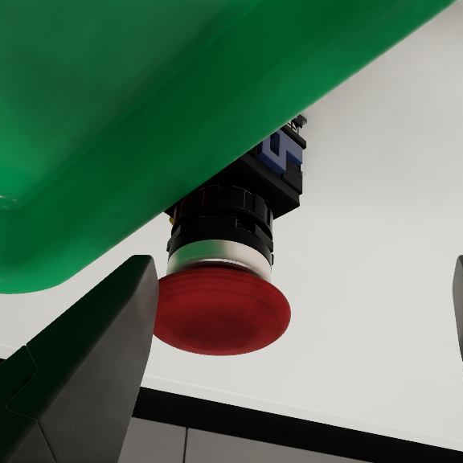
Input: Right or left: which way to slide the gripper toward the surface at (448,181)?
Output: Right.
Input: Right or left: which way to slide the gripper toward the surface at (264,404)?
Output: Left.
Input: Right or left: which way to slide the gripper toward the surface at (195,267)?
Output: Left.
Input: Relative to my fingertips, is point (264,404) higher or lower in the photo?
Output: Lower.
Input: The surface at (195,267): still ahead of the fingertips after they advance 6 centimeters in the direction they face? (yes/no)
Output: No.
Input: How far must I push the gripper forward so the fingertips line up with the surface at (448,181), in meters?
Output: 0.095 meters.
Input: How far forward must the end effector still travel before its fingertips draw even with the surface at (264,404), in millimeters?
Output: 124 millimeters.
